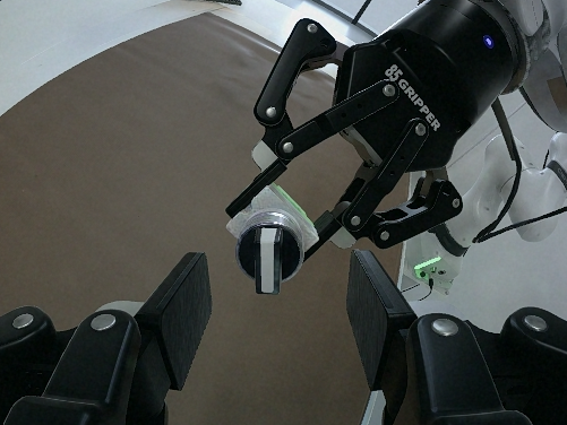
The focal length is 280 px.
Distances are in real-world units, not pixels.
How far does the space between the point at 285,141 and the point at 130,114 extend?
42.4 centimetres

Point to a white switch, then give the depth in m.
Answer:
(268, 246), 0.093 m

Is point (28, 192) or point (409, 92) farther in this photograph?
point (28, 192)

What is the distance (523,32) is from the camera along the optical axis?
0.08 meters

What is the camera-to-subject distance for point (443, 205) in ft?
0.44

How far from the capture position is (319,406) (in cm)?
31.0

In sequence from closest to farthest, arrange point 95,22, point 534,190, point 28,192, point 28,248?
point 28,248 → point 28,192 → point 534,190 → point 95,22

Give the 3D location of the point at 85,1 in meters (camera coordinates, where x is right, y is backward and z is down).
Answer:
(-0.657, -0.547, -0.695)

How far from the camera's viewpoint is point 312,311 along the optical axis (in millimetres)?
381

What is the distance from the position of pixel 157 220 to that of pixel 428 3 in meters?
0.38

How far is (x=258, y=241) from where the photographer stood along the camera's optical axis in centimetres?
9.3

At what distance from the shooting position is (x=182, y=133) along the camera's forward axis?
17.45 inches

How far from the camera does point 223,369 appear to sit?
29.4 cm

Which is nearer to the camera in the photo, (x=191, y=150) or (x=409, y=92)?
(x=409, y=92)

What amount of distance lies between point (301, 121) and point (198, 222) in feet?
1.13

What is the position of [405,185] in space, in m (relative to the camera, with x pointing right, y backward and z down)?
(0.305, -0.638, -0.066)

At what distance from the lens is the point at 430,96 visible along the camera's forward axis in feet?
0.40

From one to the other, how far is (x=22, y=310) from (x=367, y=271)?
0.08 meters
